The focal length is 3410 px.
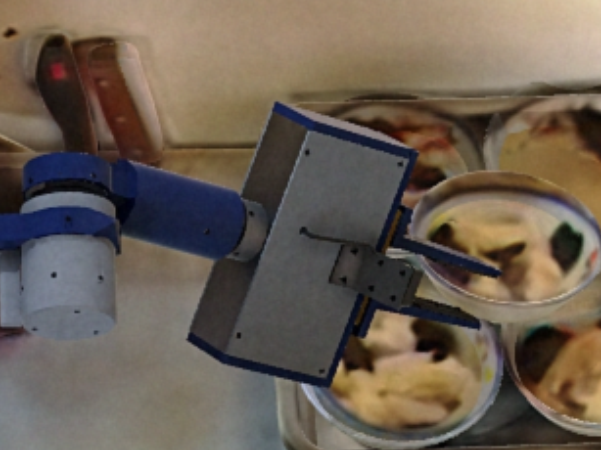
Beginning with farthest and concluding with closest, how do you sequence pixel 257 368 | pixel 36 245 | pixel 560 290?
pixel 560 290 > pixel 257 368 > pixel 36 245

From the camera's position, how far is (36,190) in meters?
1.917

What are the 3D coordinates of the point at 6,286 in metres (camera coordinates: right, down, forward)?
(-0.165, 0.035, 1.908)

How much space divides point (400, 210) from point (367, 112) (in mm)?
215

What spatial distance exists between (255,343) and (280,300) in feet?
0.097

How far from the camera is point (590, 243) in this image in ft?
7.181

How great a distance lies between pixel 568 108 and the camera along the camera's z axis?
2271 millimetres

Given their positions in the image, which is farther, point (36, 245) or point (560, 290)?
point (560, 290)

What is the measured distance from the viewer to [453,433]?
2.126 metres

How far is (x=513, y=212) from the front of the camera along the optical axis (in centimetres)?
220.1

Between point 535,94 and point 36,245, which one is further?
point 535,94

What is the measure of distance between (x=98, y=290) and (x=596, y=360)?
411mm

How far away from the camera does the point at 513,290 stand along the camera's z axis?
7.054 ft

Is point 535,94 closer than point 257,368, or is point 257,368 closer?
point 257,368

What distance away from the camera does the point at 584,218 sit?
2.198 meters

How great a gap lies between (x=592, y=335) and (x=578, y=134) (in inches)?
6.36

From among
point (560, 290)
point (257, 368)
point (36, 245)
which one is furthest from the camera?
point (560, 290)

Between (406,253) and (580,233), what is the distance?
0.112m

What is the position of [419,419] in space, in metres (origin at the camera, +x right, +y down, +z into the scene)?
(0.075, 0.122, 2.150)

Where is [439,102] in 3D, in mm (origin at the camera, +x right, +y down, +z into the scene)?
(92, -81, 2269)

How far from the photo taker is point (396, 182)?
2039 millimetres

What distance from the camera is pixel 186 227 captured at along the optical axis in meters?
1.967

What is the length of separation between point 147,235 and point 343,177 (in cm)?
13.1
